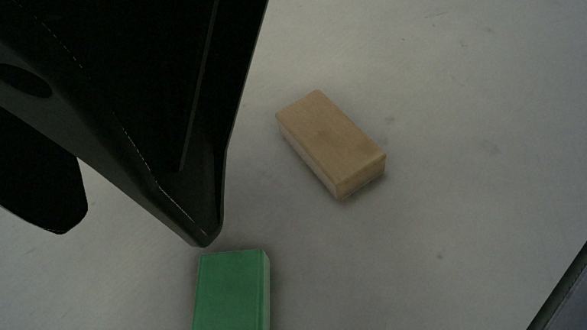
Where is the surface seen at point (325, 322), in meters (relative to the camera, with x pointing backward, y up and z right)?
(-0.156, -0.068, 0.014)

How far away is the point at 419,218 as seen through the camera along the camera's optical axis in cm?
17.6

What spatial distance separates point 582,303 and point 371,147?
0.370ft

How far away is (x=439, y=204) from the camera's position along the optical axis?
0.178 meters

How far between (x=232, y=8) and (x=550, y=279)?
0.536ft

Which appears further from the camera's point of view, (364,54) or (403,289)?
(364,54)

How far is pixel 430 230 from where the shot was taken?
172mm

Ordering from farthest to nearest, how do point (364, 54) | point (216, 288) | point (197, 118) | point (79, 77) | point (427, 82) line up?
1. point (364, 54)
2. point (427, 82)
3. point (216, 288)
4. point (197, 118)
5. point (79, 77)

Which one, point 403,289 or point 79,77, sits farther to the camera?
point 403,289

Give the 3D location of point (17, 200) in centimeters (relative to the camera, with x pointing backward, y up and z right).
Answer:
(-10.9, -1.1, -8.3)

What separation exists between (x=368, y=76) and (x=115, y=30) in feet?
0.613

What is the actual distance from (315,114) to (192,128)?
0.111 metres

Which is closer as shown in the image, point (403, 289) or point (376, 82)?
point (403, 289)

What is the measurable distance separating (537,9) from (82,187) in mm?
289

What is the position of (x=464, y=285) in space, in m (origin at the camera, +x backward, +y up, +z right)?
(-0.156, -0.052, 0.074)

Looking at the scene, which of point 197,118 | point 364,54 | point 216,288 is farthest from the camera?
point 364,54

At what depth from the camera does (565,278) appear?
17.0 cm

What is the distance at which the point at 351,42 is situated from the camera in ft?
0.835

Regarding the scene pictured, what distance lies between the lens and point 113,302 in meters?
0.176

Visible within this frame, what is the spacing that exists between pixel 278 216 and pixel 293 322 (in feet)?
0.171

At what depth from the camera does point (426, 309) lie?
0.153 metres

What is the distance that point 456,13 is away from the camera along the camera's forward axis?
0.255 meters

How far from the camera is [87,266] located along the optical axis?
0.620 feet
